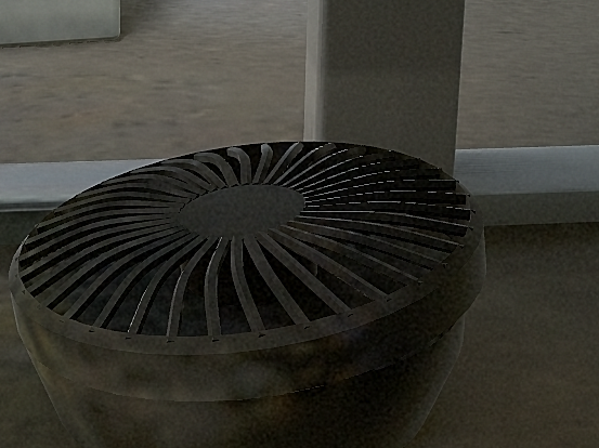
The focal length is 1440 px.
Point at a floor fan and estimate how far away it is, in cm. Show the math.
Position in the image: (197, 245)
Edges: (10, 294), (477, 294)
Apparent size = 477 − 10 = 467 px
Actual size ≈ 19.1 cm
Depth = focal length × actual size ÷ apparent size = 1440 × 19.1 ÷ 467 = 58.9 cm
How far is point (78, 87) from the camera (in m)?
1.074
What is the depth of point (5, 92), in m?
1.058
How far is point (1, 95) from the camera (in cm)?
105.0
